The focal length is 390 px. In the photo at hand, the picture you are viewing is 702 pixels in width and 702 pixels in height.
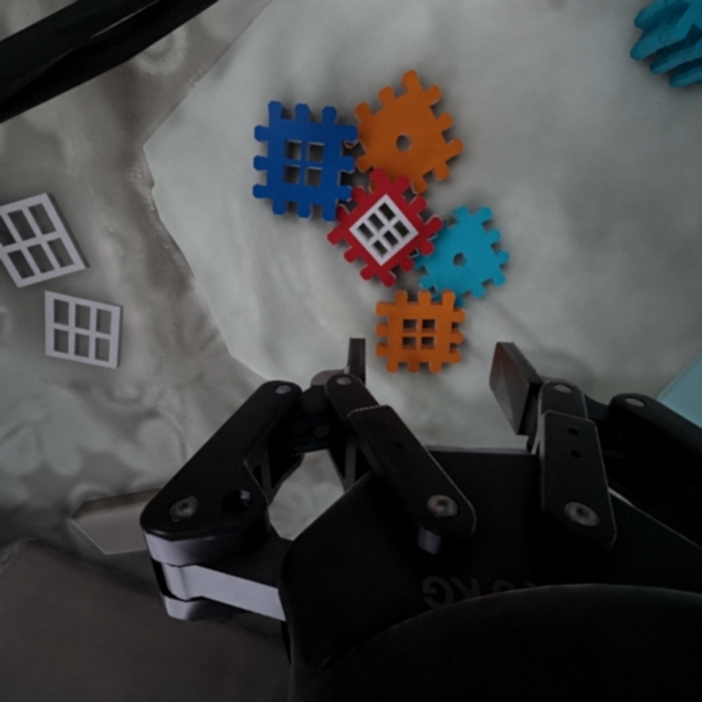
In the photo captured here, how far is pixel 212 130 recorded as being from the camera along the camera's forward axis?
18.2 cm

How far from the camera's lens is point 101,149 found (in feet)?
0.59

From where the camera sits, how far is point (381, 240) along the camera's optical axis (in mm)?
194

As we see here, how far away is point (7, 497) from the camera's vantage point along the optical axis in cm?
24.9

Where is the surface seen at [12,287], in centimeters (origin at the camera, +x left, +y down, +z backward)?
(17.7, -3.3, -20.2)

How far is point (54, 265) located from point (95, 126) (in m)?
0.07

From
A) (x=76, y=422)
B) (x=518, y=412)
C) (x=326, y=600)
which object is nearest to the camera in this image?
(x=326, y=600)

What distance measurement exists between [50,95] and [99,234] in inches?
5.94

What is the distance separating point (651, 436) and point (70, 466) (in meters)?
0.30

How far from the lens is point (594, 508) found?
0.07 metres

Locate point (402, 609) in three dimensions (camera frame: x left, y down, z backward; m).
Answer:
(-0.008, 0.041, -0.061)

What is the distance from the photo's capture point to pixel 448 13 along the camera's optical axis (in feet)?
0.56

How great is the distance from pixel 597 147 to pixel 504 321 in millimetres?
97

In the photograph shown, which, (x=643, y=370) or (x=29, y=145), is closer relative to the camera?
(x=29, y=145)

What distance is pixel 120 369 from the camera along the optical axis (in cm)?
22.2

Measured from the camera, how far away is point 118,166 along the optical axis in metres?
0.18
